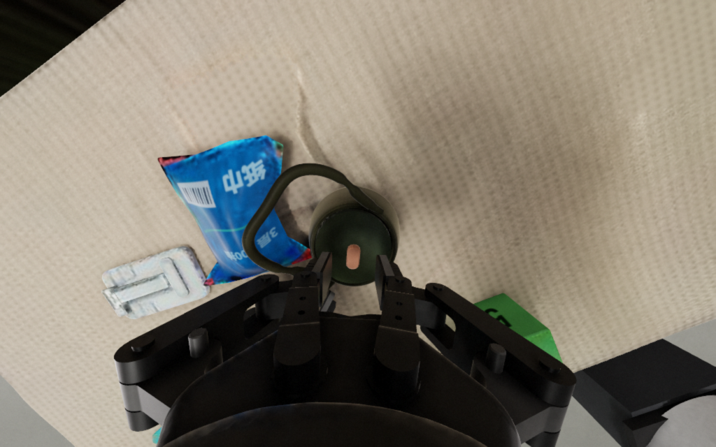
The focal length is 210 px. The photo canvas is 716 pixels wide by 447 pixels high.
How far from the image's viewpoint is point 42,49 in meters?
0.356

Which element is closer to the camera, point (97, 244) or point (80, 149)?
point (80, 149)

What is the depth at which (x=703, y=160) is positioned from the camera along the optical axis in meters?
0.228

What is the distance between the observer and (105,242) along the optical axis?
248 mm

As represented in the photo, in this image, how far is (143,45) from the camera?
20.5 centimetres

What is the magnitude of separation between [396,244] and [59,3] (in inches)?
23.93

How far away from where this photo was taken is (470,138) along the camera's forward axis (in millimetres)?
223

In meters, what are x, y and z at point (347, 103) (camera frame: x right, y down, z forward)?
(-0.011, -0.122, 0.216)

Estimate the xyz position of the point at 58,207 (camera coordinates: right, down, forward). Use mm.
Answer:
(-336, -18, 239)

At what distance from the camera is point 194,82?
21.2 centimetres

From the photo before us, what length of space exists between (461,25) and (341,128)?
14.6cm

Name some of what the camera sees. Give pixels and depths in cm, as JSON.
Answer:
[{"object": "dark green kettle", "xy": [362, 195], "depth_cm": 16.1}, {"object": "light grey rectangular slab", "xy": [175, 279], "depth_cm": 24.6}]

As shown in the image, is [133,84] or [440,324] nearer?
[440,324]

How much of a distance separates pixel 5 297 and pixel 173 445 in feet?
1.581

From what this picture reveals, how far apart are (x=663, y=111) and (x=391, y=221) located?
0.303m

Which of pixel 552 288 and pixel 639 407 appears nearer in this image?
pixel 552 288

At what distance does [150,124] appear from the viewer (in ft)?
0.723

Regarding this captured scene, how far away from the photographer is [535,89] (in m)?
0.213
